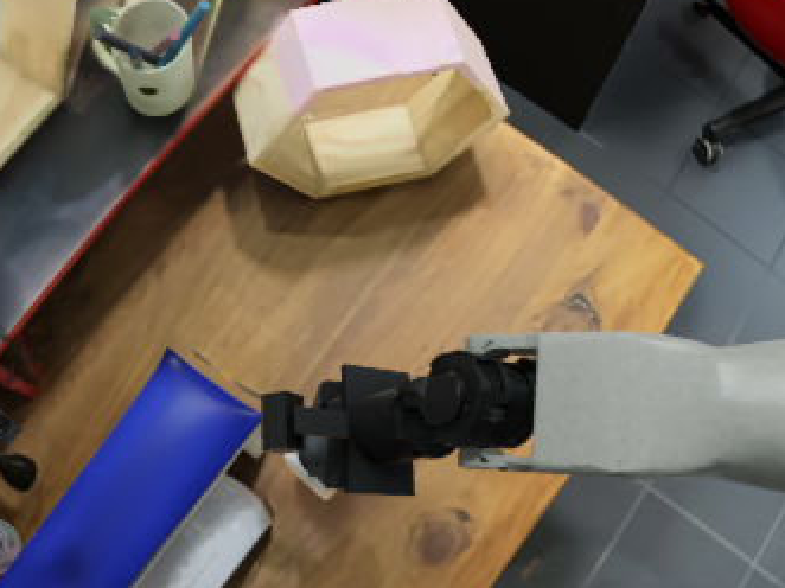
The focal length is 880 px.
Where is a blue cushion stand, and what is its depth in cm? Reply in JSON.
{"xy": [107, 553], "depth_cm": 74.5}
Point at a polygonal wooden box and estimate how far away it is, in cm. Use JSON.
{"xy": [380, 150], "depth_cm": 97.4}
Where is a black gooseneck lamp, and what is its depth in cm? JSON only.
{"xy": [20, 480], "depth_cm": 60.1}
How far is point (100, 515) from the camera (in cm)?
74.9
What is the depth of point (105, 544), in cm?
74.5
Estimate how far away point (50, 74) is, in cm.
80.1
